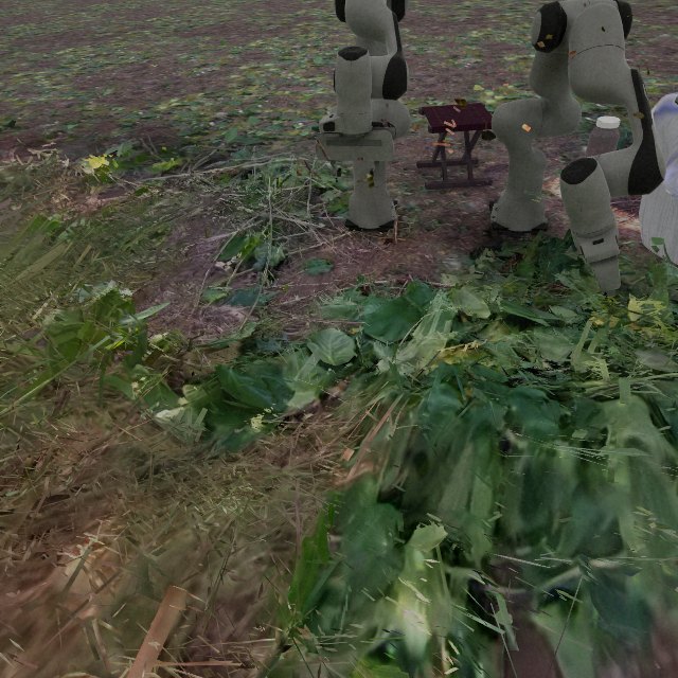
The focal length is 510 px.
I want the one farther from the camera, the pale veined leaf near [341, 353] or the low folding stool near [462, 119]. Answer in a sentence. The low folding stool is the farther one.
For my depth test, please say which of the spot at pixel [578, 119] and the large dark leaf near [253, 397] is the farther object. Answer in a sentence. The spot at pixel [578, 119] is more distant.
Tell me the distance between the pale veined leaf near [341, 353] and the low folding stool near [462, 119]. Tell me briefly. roughly 1.22 metres
Which of these two is further from the camera: the spot at pixel [665, 222], the spot at pixel [479, 309]? Answer in a sentence. The spot at pixel [665, 222] is further.
Estimate, in the real 3D scene, the distance from the spot at pixel [547, 48] to the large dark leaf near [253, 397]. Tell me briefly. Roughly 1.06 metres in a straight line.
what depth is the spot at pixel [676, 155] at
Tell me briefly. Roughly 1.22 metres from the viewpoint.
Find the depth of the spot at pixel [117, 301]. Tell me briefly. Approximately 1.14 metres.
How far away from the viewer does the spot at pixel [105, 310] sit? Tell me briefly. Looks like 1.12 metres.
